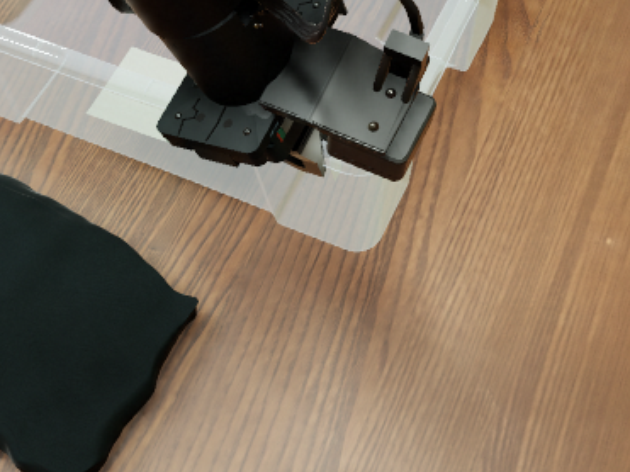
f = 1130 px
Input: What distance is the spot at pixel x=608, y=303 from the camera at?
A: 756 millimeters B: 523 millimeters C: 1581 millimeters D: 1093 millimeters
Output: A
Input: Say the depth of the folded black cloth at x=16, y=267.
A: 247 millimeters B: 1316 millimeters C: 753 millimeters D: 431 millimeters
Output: C
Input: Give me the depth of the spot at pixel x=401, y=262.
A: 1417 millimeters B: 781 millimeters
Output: B
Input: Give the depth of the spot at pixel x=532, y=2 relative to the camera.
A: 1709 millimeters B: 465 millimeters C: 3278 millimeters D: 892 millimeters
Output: D
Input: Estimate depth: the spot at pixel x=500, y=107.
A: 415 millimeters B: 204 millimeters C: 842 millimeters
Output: C
